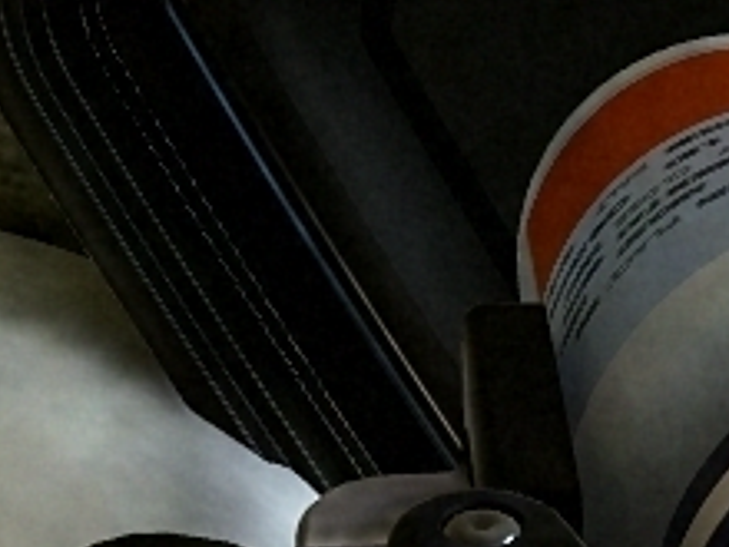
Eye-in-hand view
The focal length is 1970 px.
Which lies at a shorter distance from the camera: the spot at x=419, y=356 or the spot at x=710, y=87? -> spot at x=710, y=87
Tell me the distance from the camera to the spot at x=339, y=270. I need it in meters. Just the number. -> 0.309
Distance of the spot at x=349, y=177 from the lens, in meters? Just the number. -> 0.306
